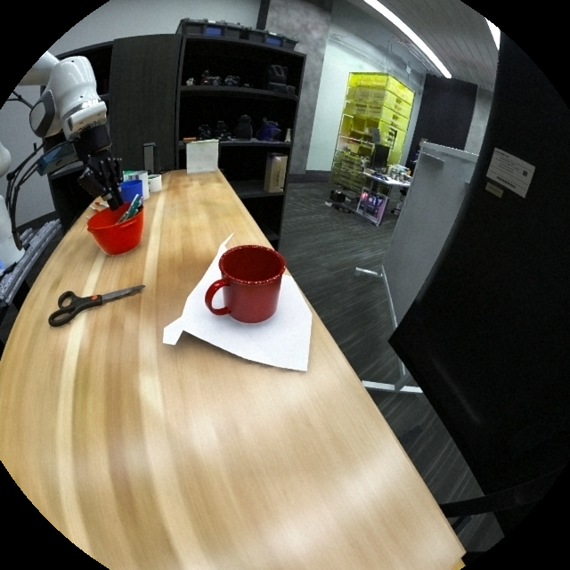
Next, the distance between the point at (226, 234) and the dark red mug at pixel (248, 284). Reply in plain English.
About 29.1 cm.
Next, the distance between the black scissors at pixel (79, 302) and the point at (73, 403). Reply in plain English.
About 17.8 cm.
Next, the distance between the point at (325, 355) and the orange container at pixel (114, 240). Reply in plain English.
About 44.4 cm.
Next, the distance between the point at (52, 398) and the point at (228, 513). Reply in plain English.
About 26.2 cm.
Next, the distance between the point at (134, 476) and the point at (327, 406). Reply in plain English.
About 23.1 cm.
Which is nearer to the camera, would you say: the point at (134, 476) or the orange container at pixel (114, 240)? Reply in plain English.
The point at (134, 476) is in front.
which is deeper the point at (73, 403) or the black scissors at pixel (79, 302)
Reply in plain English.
It's the black scissors at pixel (79, 302).
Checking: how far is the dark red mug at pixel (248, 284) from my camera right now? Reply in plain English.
Roughly 26.3 cm.
